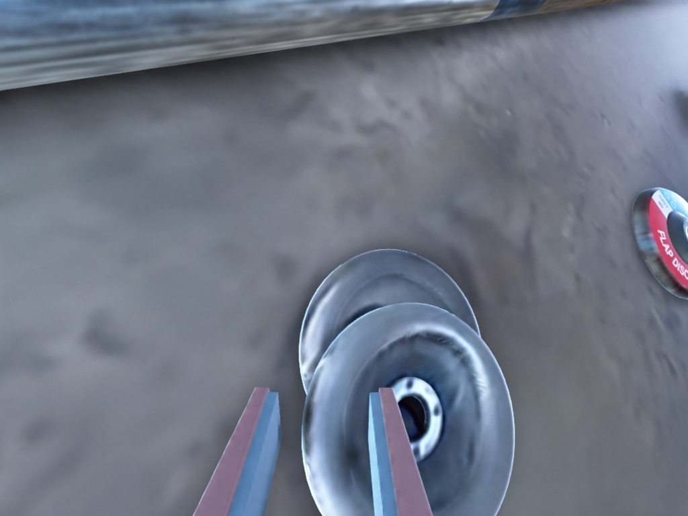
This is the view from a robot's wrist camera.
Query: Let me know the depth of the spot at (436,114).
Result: around 18.8cm
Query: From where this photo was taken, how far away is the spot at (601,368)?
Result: around 18.7cm
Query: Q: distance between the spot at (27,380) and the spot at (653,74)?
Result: around 54.1cm
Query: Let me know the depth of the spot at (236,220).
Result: around 12.7cm
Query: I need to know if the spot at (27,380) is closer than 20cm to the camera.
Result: yes
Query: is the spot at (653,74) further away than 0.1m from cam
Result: yes
